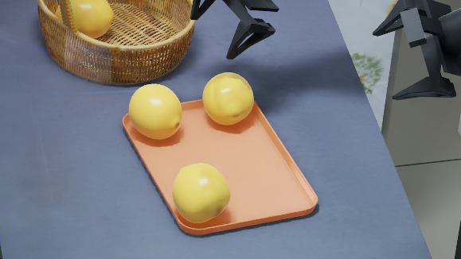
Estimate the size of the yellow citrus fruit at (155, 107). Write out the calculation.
Real size ≈ 8.1 cm
Opposite edges: (155, 84), (155, 139)
Size in the image = 139 - 84 = 55 px
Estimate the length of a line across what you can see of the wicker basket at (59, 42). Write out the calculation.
Real size ≈ 22.6 cm
Opposite edges: (45, 42), (190, 42)
Size in the image = 190 - 45 = 145 px
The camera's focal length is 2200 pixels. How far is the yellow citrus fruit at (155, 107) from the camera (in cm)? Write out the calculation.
Depth = focal length × real size / size in the image = 2200 × 8.1 / 55 = 324.0 cm
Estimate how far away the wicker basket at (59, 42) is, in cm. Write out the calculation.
Depth = focal length × real size / size in the image = 2200 × 22.6 / 145 = 342.9 cm
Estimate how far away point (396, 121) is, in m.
4.662
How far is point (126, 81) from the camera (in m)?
3.383
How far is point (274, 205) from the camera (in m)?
3.184
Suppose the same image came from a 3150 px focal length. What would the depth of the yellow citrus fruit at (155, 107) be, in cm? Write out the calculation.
Depth = focal length × real size / size in the image = 3150 × 8.1 / 55 = 463.9 cm
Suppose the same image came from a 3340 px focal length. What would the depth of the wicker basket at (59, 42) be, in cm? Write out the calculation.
Depth = focal length × real size / size in the image = 3340 × 22.6 / 145 = 520.6 cm
